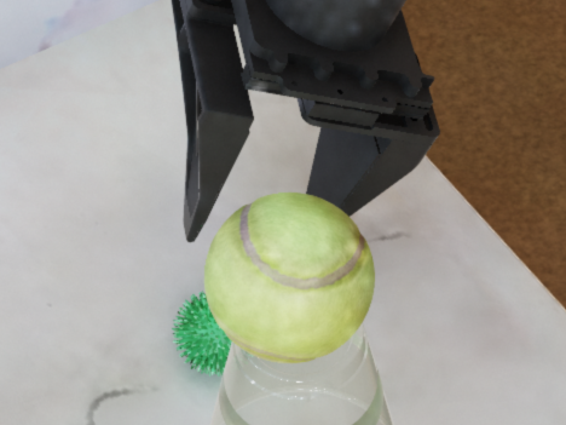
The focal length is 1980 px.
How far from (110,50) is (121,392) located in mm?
214

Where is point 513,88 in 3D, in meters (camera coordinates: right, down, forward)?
(0.253, -0.136, 2.178)

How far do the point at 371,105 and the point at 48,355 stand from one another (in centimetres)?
21.1

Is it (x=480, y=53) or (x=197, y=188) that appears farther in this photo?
(x=480, y=53)

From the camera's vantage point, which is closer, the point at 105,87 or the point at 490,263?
the point at 490,263

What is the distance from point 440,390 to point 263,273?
192 mm

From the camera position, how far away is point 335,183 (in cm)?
83.5

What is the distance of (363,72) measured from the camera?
787 mm

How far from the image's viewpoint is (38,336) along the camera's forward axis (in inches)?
35.60

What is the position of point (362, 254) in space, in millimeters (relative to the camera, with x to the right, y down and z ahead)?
(29, 16, 733)

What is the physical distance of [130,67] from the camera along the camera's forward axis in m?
1.012

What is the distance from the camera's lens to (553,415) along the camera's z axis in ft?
2.867

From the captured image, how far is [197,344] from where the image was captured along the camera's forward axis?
873 millimetres

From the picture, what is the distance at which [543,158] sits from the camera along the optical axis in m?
2.113

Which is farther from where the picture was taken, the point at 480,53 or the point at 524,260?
the point at 480,53

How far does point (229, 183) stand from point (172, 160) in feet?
0.105

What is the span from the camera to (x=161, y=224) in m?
0.945
